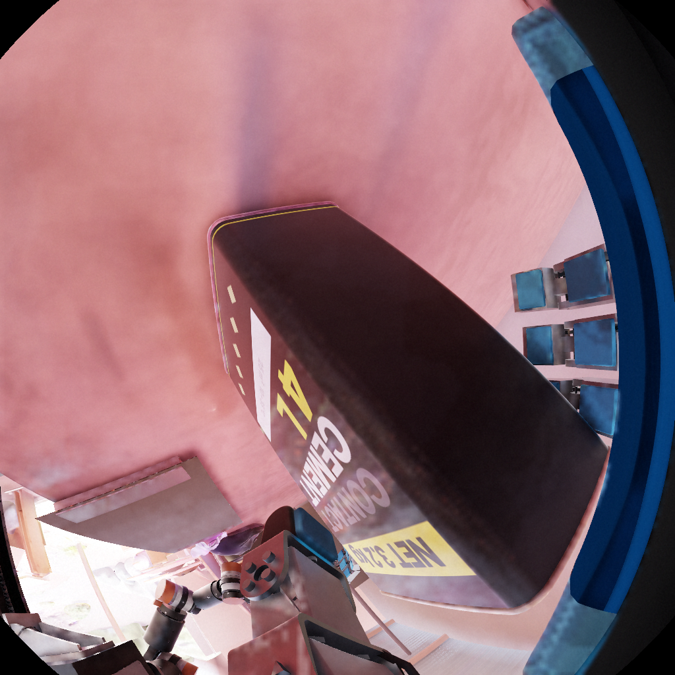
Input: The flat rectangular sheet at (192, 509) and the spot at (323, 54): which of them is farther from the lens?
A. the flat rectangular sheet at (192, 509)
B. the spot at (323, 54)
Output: A. the flat rectangular sheet at (192, 509)
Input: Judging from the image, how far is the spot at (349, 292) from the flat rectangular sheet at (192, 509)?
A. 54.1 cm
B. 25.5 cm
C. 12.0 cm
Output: A. 54.1 cm
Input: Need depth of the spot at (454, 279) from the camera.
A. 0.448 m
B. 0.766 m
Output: A. 0.448 m
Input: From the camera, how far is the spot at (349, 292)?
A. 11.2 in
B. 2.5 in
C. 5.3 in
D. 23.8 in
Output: C. 5.3 in
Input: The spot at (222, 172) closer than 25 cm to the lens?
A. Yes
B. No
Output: A. Yes
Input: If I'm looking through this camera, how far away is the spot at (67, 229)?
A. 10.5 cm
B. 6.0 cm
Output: A. 10.5 cm
